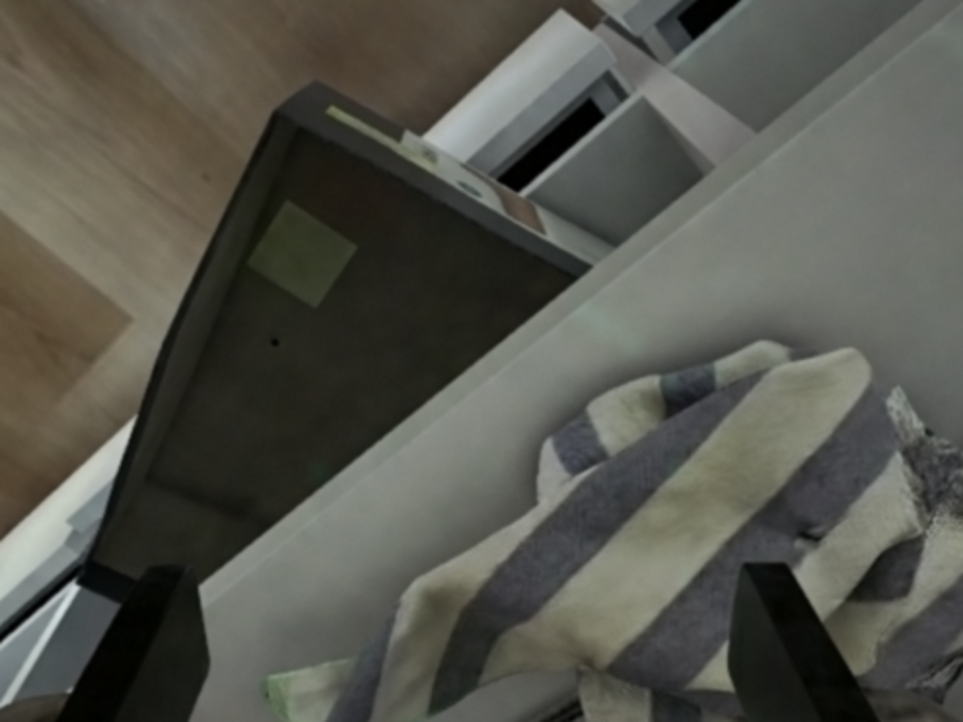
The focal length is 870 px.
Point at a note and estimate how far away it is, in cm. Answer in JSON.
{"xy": [300, 255], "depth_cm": 52.2}
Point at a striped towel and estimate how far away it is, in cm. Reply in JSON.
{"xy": [744, 452], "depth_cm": 28.2}
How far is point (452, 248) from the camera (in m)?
0.522
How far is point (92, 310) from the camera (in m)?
0.974
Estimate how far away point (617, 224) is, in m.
0.517
